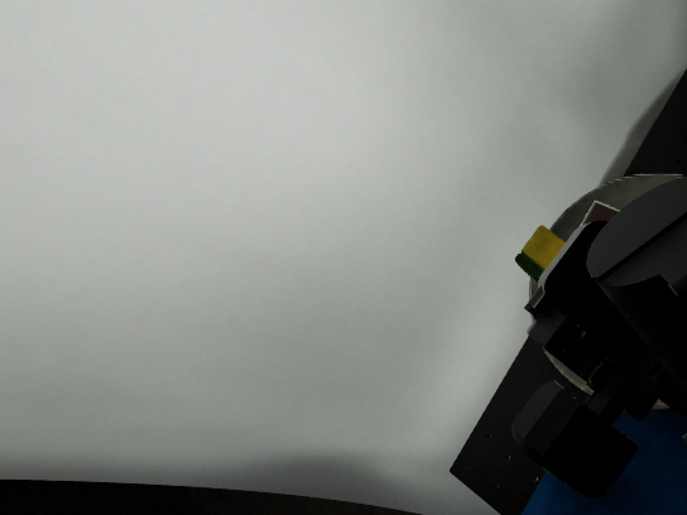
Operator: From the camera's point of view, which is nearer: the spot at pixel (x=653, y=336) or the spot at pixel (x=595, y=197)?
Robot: the spot at pixel (x=653, y=336)
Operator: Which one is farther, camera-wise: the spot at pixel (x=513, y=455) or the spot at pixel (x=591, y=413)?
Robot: the spot at pixel (x=513, y=455)
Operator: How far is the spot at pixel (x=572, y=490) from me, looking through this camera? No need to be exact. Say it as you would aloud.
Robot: fifty-two centimetres
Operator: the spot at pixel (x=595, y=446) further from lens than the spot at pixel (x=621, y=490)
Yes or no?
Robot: no
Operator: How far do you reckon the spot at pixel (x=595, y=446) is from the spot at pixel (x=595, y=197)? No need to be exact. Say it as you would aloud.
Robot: twenty-nine centimetres
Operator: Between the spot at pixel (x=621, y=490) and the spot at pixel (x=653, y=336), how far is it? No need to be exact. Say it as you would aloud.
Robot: thirty-three centimetres
